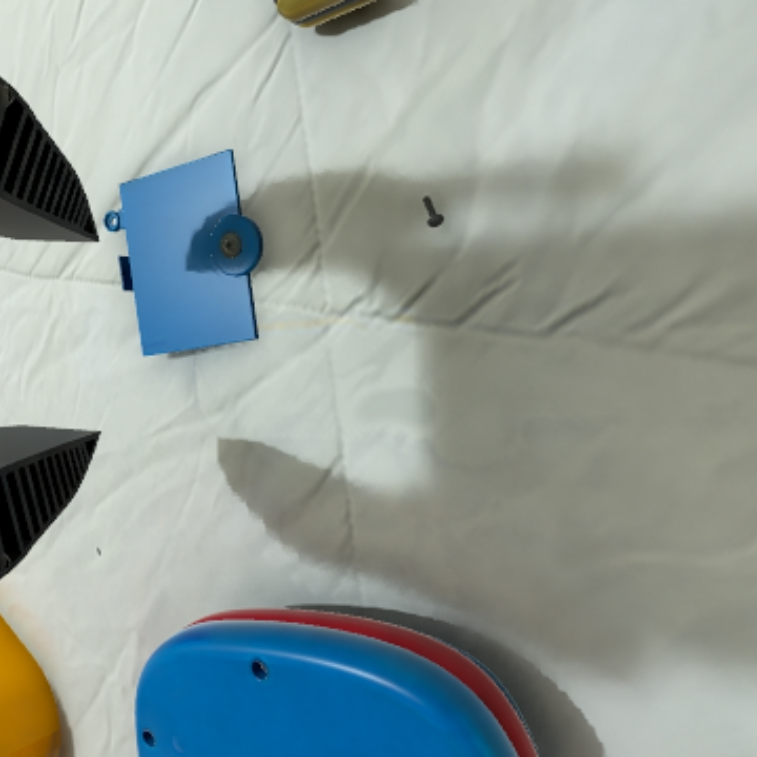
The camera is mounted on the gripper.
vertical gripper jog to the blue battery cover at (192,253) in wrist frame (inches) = up 1.0
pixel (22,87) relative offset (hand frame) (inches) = left 2.2, up 3.8 and forward 2.8
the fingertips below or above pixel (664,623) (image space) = above
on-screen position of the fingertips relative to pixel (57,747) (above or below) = above
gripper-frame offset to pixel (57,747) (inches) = left 2.3, down 7.0 and forward 3.7
